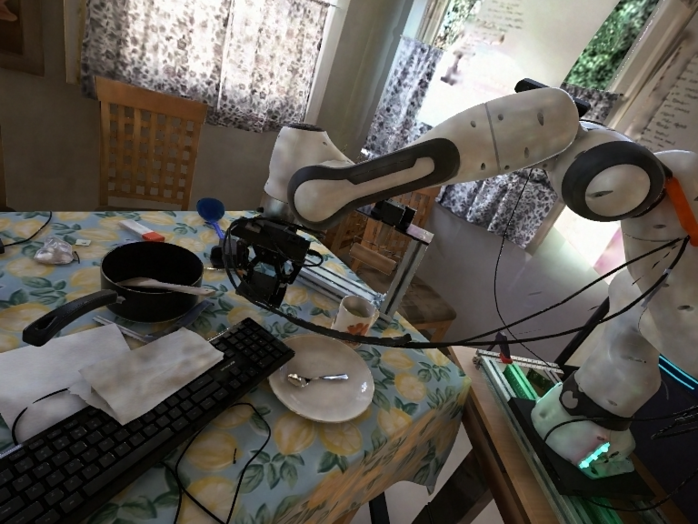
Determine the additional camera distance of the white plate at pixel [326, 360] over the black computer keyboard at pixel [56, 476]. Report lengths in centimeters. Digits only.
33.8
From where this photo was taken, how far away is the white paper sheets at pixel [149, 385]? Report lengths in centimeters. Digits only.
55.0
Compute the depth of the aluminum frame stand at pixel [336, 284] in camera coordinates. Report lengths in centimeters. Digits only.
98.5
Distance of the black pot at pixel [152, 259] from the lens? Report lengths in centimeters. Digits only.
81.0
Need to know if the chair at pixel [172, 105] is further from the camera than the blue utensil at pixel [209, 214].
yes
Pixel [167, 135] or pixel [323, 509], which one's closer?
pixel [323, 509]
